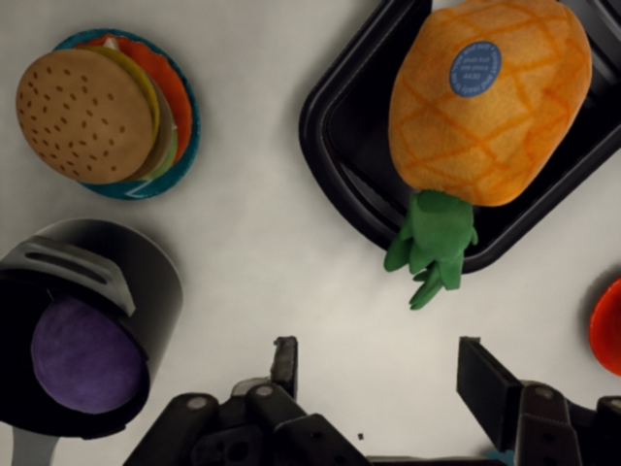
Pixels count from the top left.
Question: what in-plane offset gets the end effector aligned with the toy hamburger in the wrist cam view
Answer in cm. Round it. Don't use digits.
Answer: Left: eleven centimetres, up: ten centimetres.

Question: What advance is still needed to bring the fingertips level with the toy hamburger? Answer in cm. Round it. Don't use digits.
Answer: Four centimetres.

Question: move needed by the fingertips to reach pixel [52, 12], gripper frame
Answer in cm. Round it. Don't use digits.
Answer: Left: eighteen centimetres, up: seventeen centimetres, forward: nine centimetres.

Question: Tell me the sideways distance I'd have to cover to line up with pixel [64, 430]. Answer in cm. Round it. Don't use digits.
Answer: Left: seventeen centimetres.

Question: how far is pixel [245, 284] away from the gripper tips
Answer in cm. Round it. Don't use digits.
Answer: Fourteen centimetres.

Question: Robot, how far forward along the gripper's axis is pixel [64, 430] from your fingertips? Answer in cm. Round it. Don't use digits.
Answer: Six centimetres.

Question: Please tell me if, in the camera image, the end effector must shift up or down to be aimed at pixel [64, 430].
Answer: Down.

